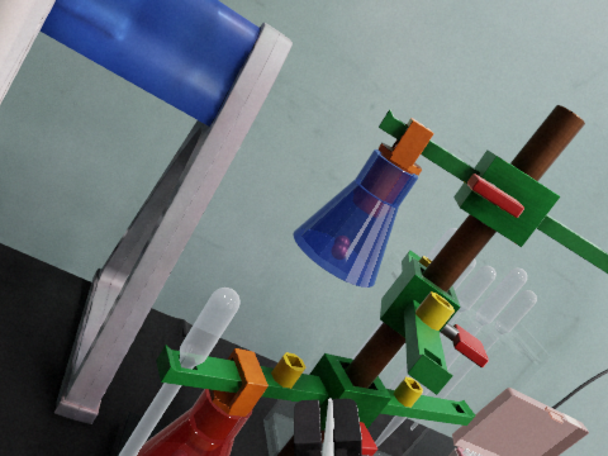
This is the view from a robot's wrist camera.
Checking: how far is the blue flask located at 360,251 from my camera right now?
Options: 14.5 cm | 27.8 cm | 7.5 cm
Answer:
27.8 cm
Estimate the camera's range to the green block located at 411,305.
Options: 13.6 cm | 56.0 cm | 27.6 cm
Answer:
27.6 cm
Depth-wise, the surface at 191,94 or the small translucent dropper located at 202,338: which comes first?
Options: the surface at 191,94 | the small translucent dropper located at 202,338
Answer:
the small translucent dropper located at 202,338
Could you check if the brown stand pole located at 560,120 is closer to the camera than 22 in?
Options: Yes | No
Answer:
Yes
